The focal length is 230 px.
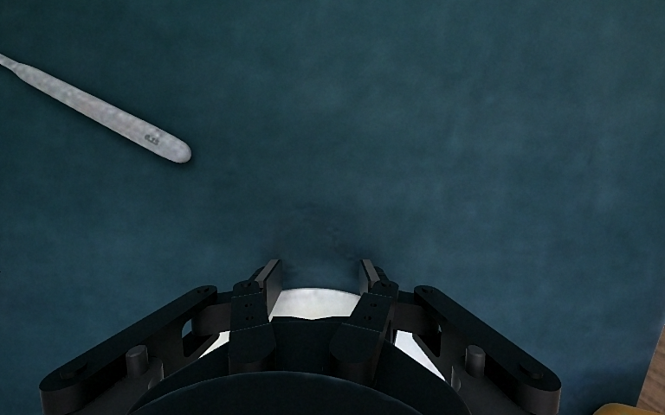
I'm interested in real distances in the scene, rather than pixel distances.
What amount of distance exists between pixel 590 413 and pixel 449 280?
0.155 metres

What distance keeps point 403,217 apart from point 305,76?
0.378 ft

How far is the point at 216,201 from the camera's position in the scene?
162mm

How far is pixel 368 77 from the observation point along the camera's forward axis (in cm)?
15.3

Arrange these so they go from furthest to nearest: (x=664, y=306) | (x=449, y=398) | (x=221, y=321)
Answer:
(x=664, y=306) > (x=221, y=321) > (x=449, y=398)

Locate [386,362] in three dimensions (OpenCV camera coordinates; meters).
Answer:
(0.016, 0.045, 0.067)

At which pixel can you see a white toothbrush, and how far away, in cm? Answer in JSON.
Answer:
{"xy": [75, 97], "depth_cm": 14.6}

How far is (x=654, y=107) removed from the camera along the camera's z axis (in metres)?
0.155

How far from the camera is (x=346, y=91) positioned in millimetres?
154

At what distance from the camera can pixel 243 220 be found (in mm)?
163

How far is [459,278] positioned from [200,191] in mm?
193

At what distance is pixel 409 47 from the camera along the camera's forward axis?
0.151m

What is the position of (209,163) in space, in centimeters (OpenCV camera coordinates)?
(-8.4, -3.0, 15.9)

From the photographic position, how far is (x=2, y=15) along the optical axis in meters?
0.149

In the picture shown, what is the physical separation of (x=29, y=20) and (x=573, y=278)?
1.333ft

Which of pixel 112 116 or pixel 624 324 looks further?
pixel 624 324

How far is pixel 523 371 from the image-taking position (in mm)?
63

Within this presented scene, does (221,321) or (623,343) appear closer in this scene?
(221,321)
